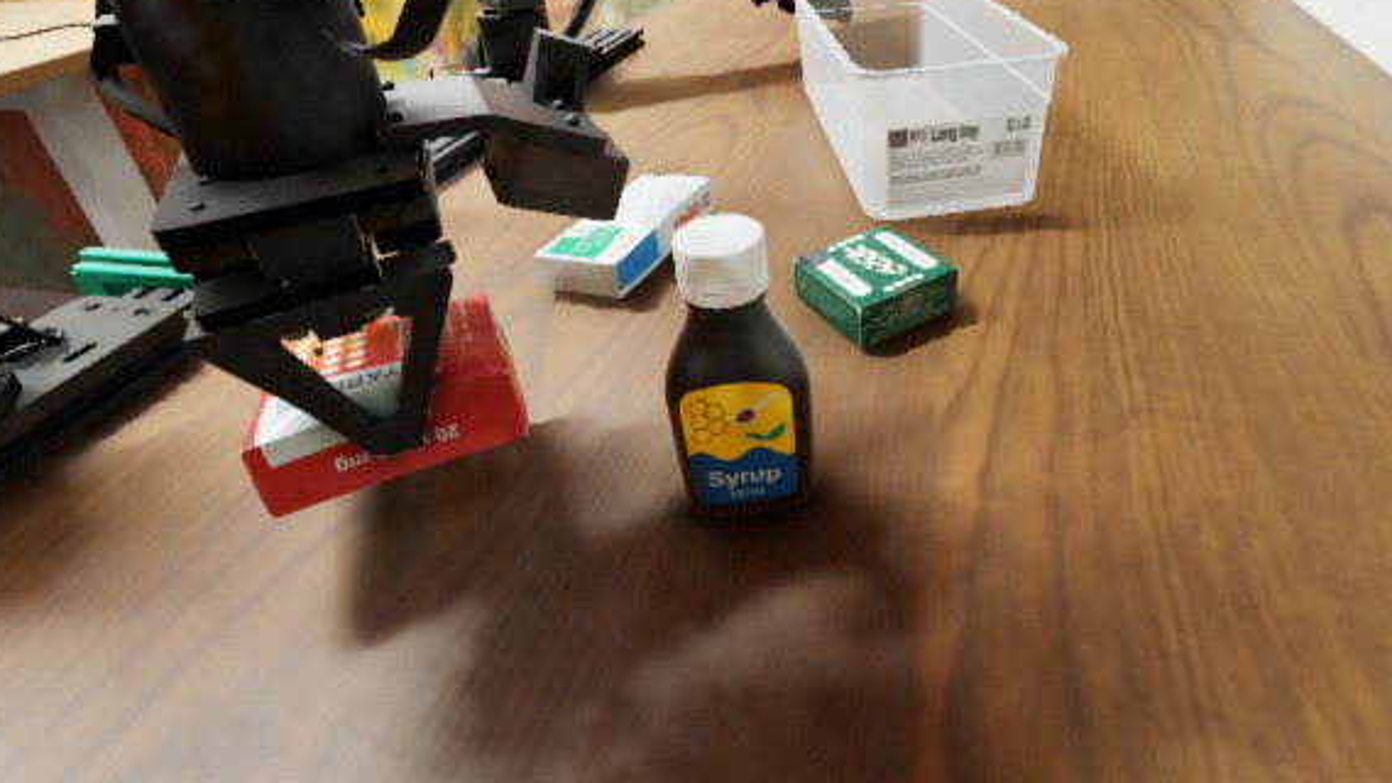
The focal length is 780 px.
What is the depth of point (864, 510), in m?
0.299
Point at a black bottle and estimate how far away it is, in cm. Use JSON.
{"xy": [766, 458], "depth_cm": 28.3}
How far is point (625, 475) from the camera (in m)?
0.322
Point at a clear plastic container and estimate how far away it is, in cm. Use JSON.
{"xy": [952, 128], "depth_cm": 46.5}
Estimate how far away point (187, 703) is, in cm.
24.8
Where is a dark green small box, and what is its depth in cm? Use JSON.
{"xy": [877, 272], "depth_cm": 39.7}
